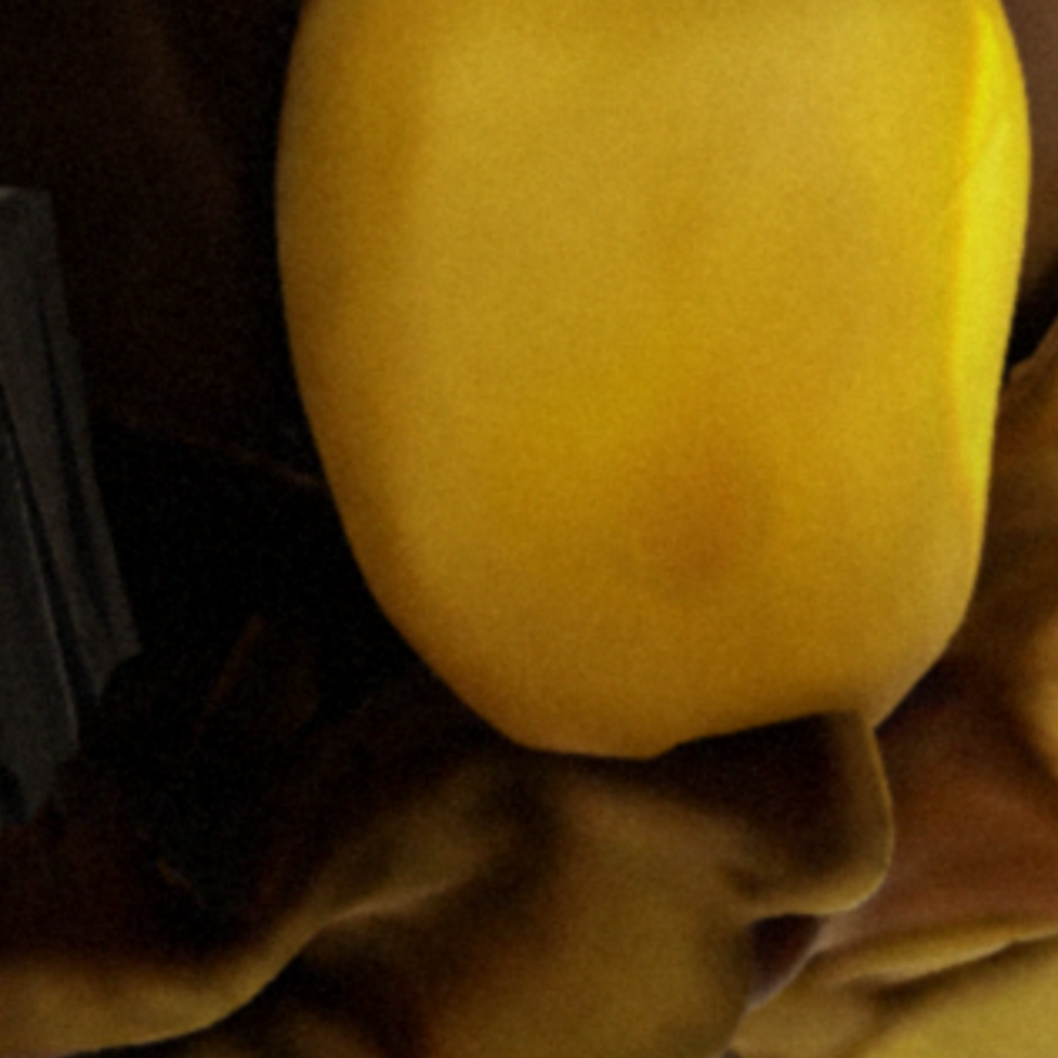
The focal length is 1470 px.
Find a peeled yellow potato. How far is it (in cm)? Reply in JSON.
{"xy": [537, 118], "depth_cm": 8.5}
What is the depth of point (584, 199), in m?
0.09
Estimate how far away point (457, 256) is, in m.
0.09
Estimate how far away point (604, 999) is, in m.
0.12
